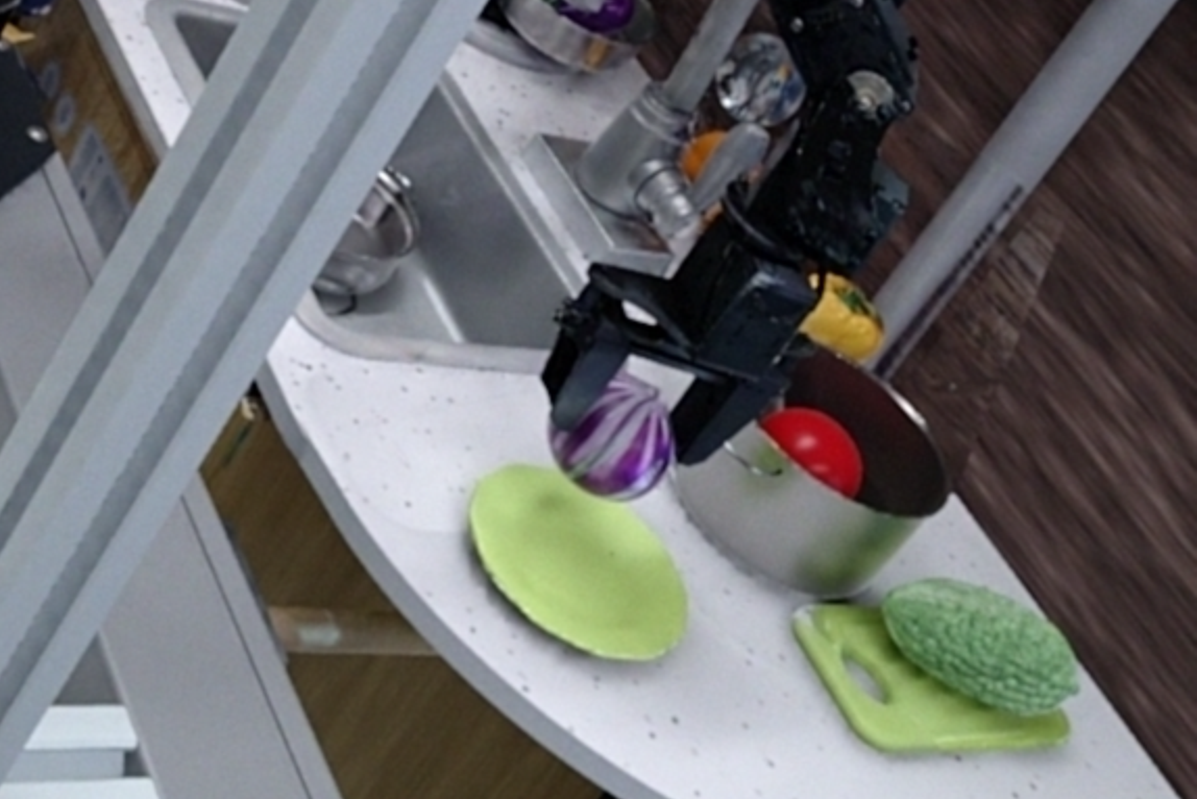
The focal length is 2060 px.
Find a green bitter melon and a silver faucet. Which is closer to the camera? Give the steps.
Green bitter melon: at (1006, 651), depth ≈ 83.5 cm
Silver faucet: at (614, 215), depth ≈ 102.2 cm
Compare the depths: 83.5 < 102.2
Closer: green bitter melon
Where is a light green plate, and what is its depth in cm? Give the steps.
Position in the image: (591, 568)
Edges: (489, 473), (666, 650)
Size in pixels = sqrt((666 - 489)^2 + (650 - 473)^2) = 250 px
Actual size ≈ 9.6 cm
Depth = focal length * actual size / size in pixels = 2060 * 9.6 / 250 = 79.1 cm
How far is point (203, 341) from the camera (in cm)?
45.6
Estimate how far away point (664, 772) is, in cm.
73.7
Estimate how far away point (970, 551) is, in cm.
97.4
